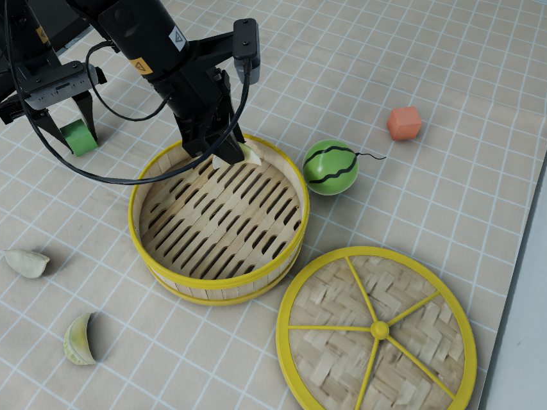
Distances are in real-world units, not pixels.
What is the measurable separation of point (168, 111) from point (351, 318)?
0.422m

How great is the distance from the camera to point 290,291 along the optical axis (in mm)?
457

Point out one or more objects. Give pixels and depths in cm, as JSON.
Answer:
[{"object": "green dumpling", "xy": [77, 338], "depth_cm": 41.8}, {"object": "white dumpling", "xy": [15, 257], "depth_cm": 46.4}, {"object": "green cube block", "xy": [73, 130], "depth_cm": 55.2}, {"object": "orange cube block", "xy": [401, 123], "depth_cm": 57.5}, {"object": "green striped watermelon ball", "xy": [335, 156], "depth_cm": 49.0}, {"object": "yellow rimmed steamer lid", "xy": [406, 360], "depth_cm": 41.1}]

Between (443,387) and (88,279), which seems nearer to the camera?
(443,387)

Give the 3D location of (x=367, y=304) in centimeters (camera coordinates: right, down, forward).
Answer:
(10.5, 11.2, 43.9)

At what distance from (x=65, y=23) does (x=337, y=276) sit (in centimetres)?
67.3

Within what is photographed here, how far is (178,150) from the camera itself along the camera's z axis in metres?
0.518

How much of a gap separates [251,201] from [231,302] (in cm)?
14.7

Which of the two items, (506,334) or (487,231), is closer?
(506,334)

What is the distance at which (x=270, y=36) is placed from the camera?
722 millimetres

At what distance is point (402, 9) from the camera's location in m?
0.778

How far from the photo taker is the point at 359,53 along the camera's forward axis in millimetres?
708

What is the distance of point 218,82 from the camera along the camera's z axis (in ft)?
1.301

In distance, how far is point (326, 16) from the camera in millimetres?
761

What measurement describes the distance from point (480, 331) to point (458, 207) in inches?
6.59

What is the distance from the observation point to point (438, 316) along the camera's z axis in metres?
0.443

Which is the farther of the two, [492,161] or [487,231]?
[492,161]

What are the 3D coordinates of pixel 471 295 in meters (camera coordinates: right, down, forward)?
(0.240, 0.109, 0.481)
